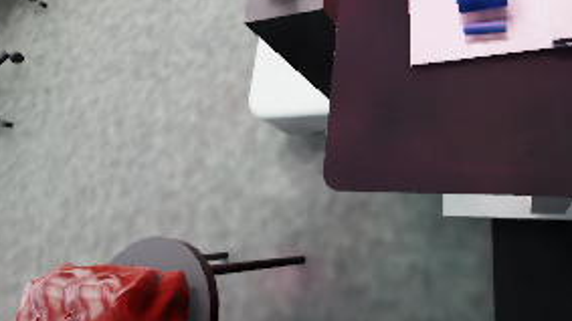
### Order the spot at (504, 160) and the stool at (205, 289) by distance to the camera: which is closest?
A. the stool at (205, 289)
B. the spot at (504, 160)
B

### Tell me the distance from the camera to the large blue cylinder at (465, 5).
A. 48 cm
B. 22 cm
A

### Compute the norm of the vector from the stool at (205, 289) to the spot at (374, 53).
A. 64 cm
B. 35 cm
A

